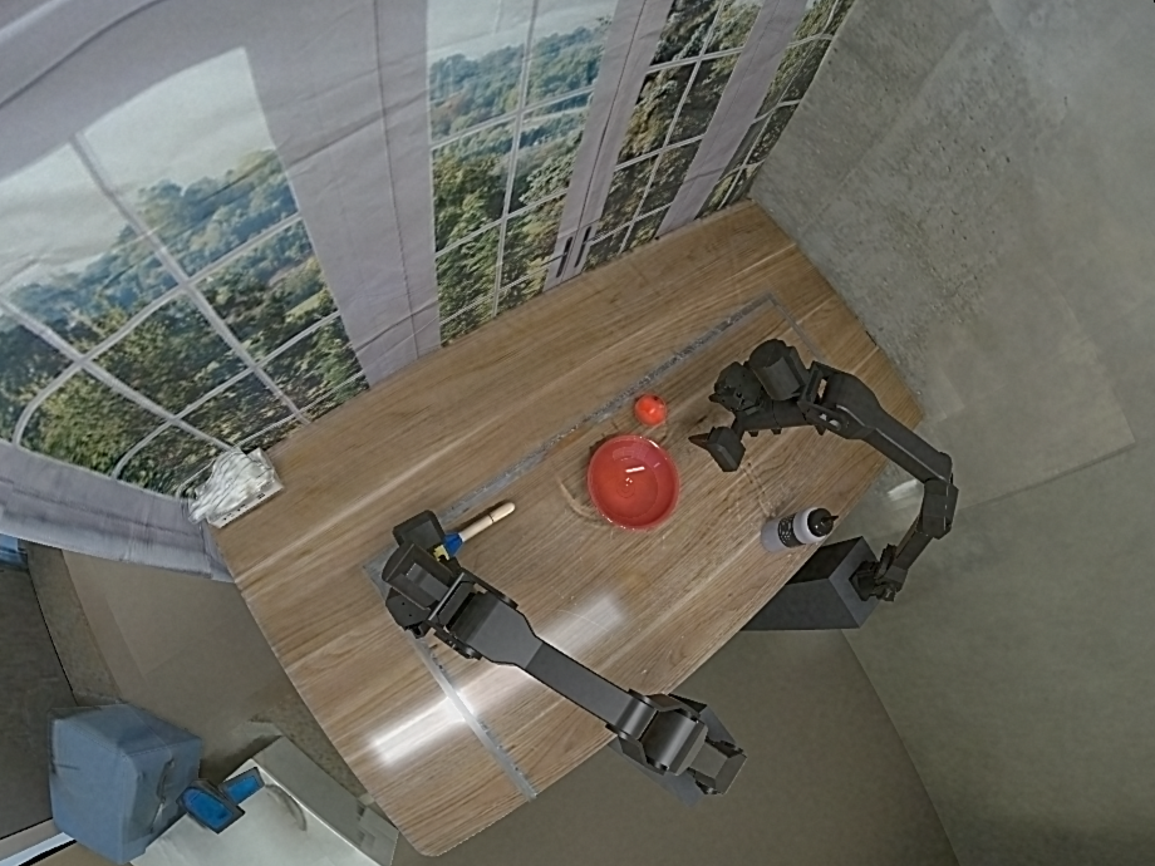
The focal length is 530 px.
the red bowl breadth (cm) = 16.4
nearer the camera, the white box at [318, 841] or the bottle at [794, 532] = bottle
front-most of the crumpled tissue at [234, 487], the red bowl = crumpled tissue
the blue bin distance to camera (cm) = 92.0
